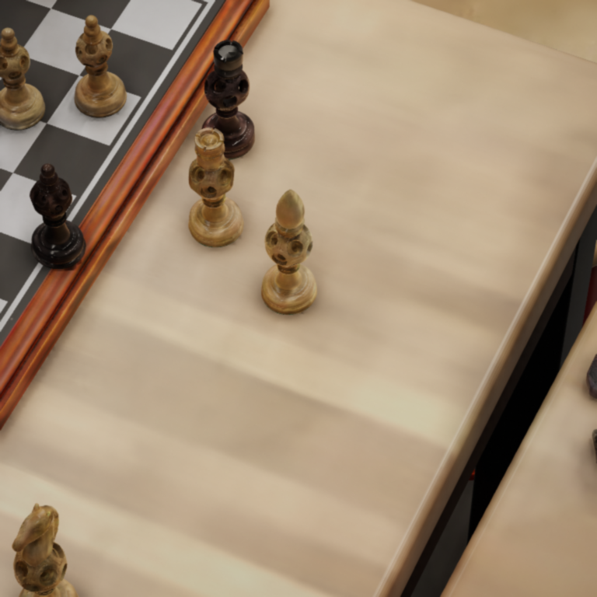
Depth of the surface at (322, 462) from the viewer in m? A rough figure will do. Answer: 1.2 m.
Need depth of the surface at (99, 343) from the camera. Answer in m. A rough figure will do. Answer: 1.2 m.
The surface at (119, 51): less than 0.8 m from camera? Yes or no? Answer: No.
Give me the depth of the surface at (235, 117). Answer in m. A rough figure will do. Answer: 1.3 m.
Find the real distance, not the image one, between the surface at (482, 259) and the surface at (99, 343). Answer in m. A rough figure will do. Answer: 0.2 m.
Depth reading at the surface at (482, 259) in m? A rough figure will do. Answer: 1.3 m.
